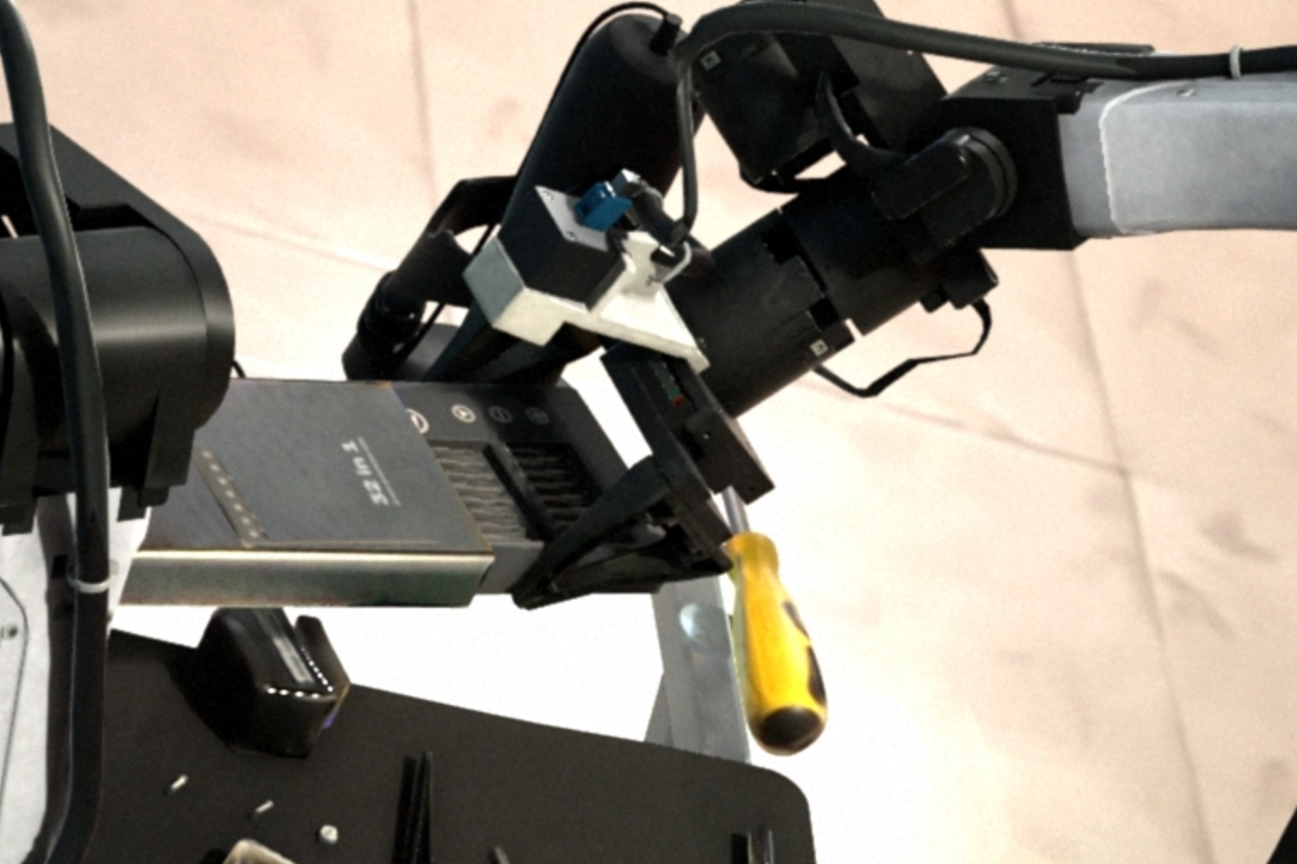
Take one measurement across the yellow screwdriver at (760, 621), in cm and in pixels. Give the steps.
True size ≈ 2.7 cm
Edge pixels: (732, 627), (800, 613)
Size in pixels = √((800 - 732)² + (627 - 613)²) = 69 px
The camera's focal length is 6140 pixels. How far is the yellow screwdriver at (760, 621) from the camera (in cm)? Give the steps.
Distance from the camera = focal length × true size / size in pixels = 6140 × 2.7 / 69 = 240.3 cm
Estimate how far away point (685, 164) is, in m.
2.16
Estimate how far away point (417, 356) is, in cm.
244.9
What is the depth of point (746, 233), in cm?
223.7
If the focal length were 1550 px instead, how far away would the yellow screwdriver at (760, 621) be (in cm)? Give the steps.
Distance from the camera = focal length × true size / size in pixels = 1550 × 2.7 / 69 = 60.7 cm
